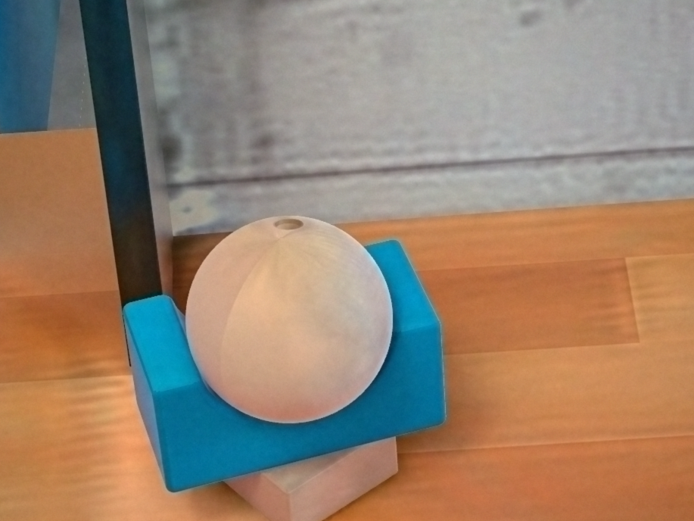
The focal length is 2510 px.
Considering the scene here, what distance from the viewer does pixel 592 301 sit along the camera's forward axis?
1.884ft

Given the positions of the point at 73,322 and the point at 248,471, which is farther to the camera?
the point at 73,322

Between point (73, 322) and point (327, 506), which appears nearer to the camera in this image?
point (327, 506)

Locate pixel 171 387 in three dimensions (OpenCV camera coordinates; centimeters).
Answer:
(-3.5, 2.5, 49.6)

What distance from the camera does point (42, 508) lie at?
1.752 feet

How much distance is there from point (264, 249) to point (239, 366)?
0.023 metres

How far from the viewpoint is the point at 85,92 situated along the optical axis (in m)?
1.568

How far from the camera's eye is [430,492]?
20.90 inches

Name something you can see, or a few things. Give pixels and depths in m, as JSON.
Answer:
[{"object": "wooden ball", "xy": [289, 356], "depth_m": 0.482}]

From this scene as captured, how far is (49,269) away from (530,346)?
117 mm

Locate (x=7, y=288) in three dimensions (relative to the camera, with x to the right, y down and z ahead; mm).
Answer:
(-80, 7, 590)

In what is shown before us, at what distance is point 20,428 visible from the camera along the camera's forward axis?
0.554m

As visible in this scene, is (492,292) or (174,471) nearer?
(174,471)

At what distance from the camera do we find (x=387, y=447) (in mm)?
528

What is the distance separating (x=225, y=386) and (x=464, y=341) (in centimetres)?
9.1

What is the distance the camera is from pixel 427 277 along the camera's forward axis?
58.4 cm

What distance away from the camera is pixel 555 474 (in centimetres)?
53.3

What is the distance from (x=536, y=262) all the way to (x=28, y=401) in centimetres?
12.2
